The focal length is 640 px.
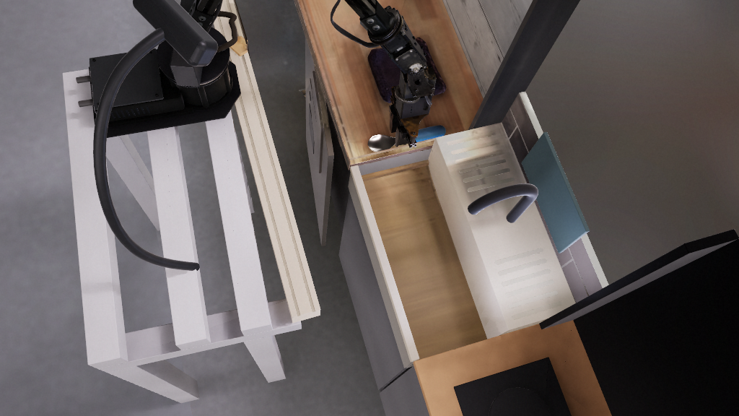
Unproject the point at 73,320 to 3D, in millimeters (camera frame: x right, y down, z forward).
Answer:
(-659, 250, 1423)

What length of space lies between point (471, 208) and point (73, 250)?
1036 mm

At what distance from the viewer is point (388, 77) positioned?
105.3 cm

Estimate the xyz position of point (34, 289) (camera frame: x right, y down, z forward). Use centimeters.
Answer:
(-75.5, 18.5, 143.8)

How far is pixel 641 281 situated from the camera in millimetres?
700

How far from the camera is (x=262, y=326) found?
84.8 centimetres

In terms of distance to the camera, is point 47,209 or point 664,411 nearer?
point 664,411

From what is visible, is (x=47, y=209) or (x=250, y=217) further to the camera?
(x=47, y=209)

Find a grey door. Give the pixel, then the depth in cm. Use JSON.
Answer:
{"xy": [323, 141], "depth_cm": 108.4}

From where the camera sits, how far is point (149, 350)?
86.3 cm

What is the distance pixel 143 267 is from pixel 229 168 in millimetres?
668

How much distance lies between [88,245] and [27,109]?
0.914 metres

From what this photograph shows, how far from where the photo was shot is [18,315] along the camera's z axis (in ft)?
4.644

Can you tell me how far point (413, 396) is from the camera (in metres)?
0.998

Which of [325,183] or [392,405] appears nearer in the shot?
[325,183]

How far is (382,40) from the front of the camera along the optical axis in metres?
0.807

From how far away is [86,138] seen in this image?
92.5 cm

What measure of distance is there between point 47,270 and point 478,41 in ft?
3.552
